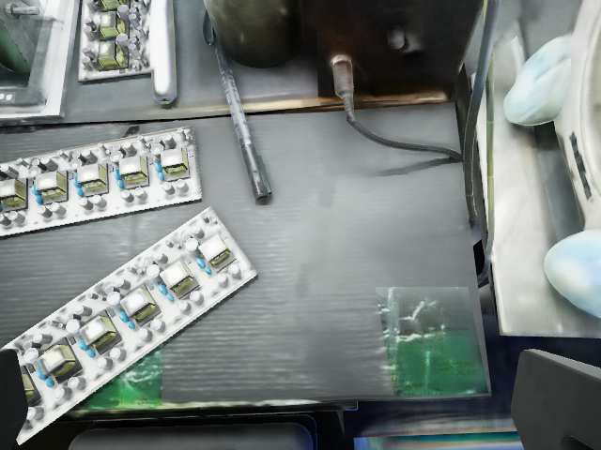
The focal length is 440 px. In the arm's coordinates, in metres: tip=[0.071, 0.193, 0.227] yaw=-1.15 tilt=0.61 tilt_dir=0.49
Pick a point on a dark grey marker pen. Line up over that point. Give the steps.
Dark grey marker pen: at (241, 137)
Where the gripper would land: (310, 371)
Error right in the image ≈ -0.055 m
Error up in the image ≈ 0.183 m
Image right, in the arm's axes = (cos(yaw), sin(yaw)) = (cos(-1.15), sin(-1.15)) = (0.408, -0.913)
Image up, in the arm's axes = (-sin(yaw), cos(yaw)) = (0.913, 0.408)
Move = error right · image right + error up · image up = -0.055 · (0.408, -0.913) + 0.183 · (0.913, 0.408) = (0.145, 0.125) m
Goal = tip + move = (0.071, 0.193) + (0.145, 0.125) = (0.216, 0.318) m
Distance to move = √(0.145² + 0.125²) = 0.191 m
Lined up already (within 0.02 m)? 0.191 ≥ 0.02, so no
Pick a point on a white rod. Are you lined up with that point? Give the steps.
White rod: at (161, 45)
Where the gripper would land: (310, 371)
Error right in the image ≈ -0.129 m
Error up in the image ≈ 0.275 m
Image right, in the arm's axes = (cos(yaw), sin(yaw)) = (cos(-1.15), sin(-1.15)) = (0.408, -0.913)
Image up, in the arm's axes = (-sin(yaw), cos(yaw)) = (0.913, 0.408)
Move = error right · image right + error up · image up = -0.129 · (0.408, -0.913) + 0.275 · (0.913, 0.408) = (0.198, 0.230) m
Goal = tip + move = (0.071, 0.193) + (0.198, 0.230) = (0.269, 0.423) m
Distance to move = √(0.198² + 0.230²) = 0.303 m
Lined up (within 0.02 m)? 0.303 ≥ 0.02, so no
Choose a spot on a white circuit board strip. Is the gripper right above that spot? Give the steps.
White circuit board strip: at (98, 179)
Where the gripper would land: (310, 371)
Error right in the image ≈ -0.166 m
Error up in the image ≈ 0.146 m
Image right, in the arm's axes = (cos(yaw), sin(yaw)) = (cos(-1.15), sin(-1.15)) = (0.408, -0.913)
Image up, in the arm's axes = (-sin(yaw), cos(yaw)) = (0.913, 0.408)
Move = error right · image right + error up · image up = -0.166 · (0.408, -0.913) + 0.146 · (0.913, 0.408) = (0.066, 0.211) m
Goal = tip + move = (0.071, 0.193) + (0.066, 0.211) = (0.137, 0.404) m
Distance to move = √(0.066² + 0.211²) = 0.221 m
Lined up (within 0.02 m)? 0.221 ≥ 0.02, so no
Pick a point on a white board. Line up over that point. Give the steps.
White board: at (51, 113)
Where the gripper would land: (310, 371)
Error right in the image ≈ -0.223 m
Error up in the image ≈ 0.214 m
Image right, in the arm's axes = (cos(yaw), sin(yaw)) = (cos(-1.15), sin(-1.15)) = (0.408, -0.913)
Image up, in the arm's axes = (-sin(yaw), cos(yaw)) = (0.913, 0.408)
Move = error right · image right + error up · image up = -0.223 · (0.408, -0.913) + 0.214 · (0.913, 0.408) = (0.104, 0.291) m
Goal = tip + move = (0.071, 0.193) + (0.104, 0.291) = (0.175, 0.484) m
Distance to move = √(0.104² + 0.291²) = 0.309 m
Lined up already (within 0.02 m)? 0.309 ≥ 0.02, so no
